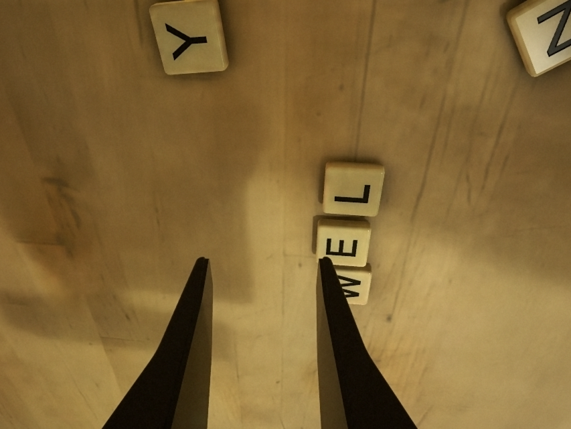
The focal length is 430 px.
(1) Tell me which of the point at (155, 74) and the point at (46, 171) is more distant from the lens.
Solution: point at (46, 171)
(2) how far apart the point at (46, 171) and the point at (65, 41)
Use metres. Leave out the unit.
Solution: 0.053
(3) the depth at the point at (268, 326), in metres? Leave out the unit.
Solution: 0.200
(4) Depth reading at the point at (100, 9), in metres? Leave out the unit.
Solution: 0.123
(5) How far is the point at (341, 94) from where the picture was taken, in metres? Leave out the unit.
Solution: 0.131
